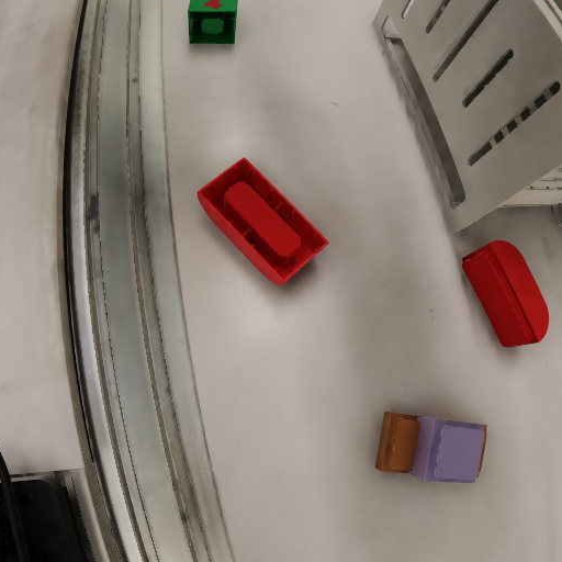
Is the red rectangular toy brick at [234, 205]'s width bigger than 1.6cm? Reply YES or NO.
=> YES
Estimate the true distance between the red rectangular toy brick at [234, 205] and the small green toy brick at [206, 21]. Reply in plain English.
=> Going straight from the red rectangular toy brick at [234, 205] to the small green toy brick at [206, 21] covers 14.5cm.
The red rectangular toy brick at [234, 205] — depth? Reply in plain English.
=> From where the picture was taken, the red rectangular toy brick at [234, 205] is about 19.5cm away.
